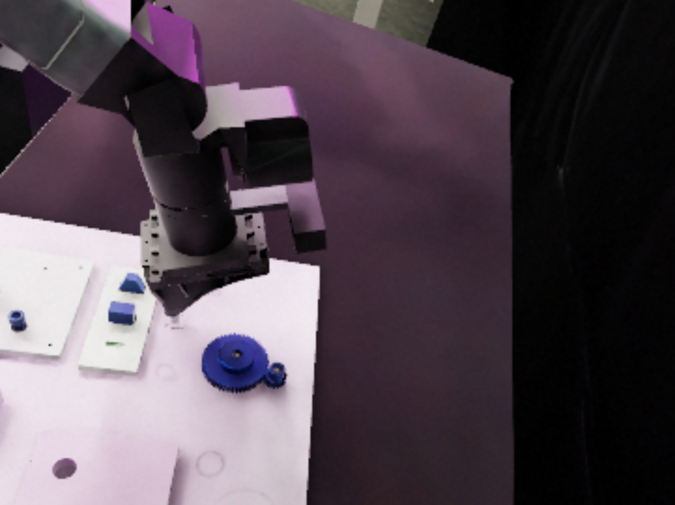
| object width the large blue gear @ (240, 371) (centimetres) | 6.1 |
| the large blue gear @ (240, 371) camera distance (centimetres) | 58.4 |
